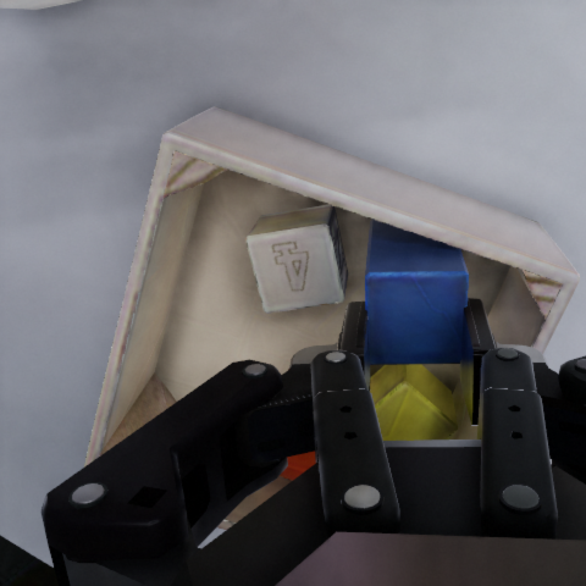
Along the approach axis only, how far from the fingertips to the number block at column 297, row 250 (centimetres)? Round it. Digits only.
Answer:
4
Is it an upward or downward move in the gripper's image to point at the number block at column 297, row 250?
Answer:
up
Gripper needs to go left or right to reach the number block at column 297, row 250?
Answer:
left
